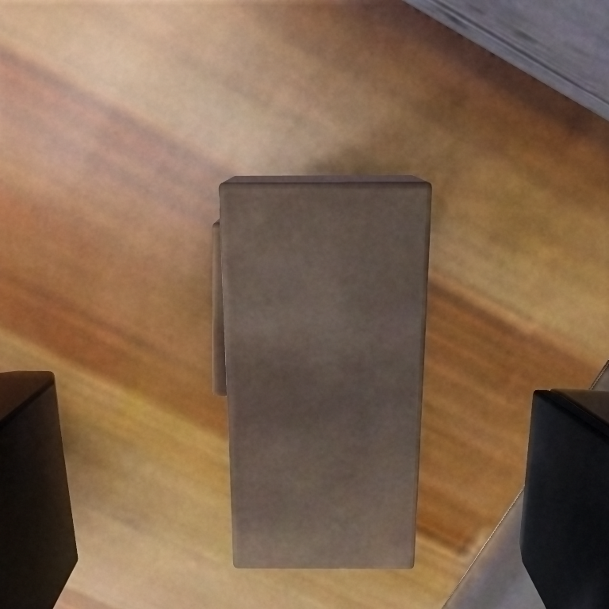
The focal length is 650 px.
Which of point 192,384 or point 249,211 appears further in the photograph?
point 192,384

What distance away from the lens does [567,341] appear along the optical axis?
154 mm

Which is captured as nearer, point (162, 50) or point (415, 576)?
point (162, 50)

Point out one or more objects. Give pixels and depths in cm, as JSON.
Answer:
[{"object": "rectangular block", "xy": [331, 360], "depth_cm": 9.2}]

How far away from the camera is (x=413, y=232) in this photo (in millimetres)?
87

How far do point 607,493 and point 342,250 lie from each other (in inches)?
1.80

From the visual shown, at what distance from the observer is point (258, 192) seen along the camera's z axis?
0.086m

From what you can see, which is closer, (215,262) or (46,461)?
(46,461)

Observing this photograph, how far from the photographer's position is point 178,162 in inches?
5.68

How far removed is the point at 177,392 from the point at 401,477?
0.077 meters

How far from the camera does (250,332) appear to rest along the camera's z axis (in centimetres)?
9.1

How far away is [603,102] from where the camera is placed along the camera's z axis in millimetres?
129

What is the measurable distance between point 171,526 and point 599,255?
0.125 m

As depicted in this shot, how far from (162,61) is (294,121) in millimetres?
31

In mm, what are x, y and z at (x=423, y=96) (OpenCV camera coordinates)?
(26, -45, 140)

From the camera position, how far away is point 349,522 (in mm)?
98

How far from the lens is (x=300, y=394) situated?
0.093 meters

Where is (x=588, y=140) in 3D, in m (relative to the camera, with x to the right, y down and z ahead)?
(0.062, -0.036, 0.142)
